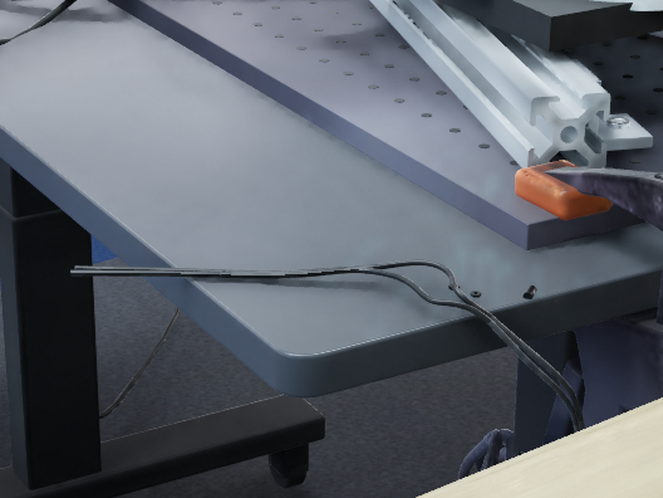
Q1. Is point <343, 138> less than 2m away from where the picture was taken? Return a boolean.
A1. True

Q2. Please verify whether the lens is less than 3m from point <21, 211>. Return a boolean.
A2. True

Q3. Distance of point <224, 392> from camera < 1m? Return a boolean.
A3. False

